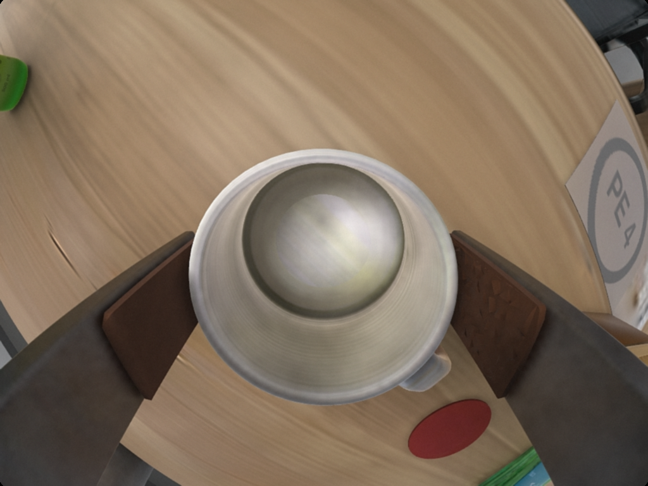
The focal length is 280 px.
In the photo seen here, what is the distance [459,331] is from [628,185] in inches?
12.67

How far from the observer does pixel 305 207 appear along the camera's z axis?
0.464 feet

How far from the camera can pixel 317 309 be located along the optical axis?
152mm

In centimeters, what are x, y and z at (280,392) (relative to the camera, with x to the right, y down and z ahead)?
(-1.3, 4.5, 7.5)

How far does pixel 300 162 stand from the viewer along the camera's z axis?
0.063 metres

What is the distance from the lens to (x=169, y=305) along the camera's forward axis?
62mm

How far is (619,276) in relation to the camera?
18.6cm

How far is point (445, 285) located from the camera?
0.232 feet

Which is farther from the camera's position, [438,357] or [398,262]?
[398,262]

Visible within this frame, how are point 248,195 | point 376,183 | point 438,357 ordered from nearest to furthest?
point 438,357 < point 248,195 < point 376,183

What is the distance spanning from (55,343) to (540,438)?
0.288 feet

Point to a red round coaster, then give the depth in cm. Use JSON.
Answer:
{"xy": [450, 428], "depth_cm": 21.1}

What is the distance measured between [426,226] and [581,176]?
0.227 m

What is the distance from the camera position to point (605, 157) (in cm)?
16.2

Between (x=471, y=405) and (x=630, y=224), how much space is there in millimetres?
273

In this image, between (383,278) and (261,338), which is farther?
(383,278)

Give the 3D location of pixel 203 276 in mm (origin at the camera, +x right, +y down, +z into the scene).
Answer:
(-34, 9, 72)

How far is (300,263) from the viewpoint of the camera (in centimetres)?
14.7
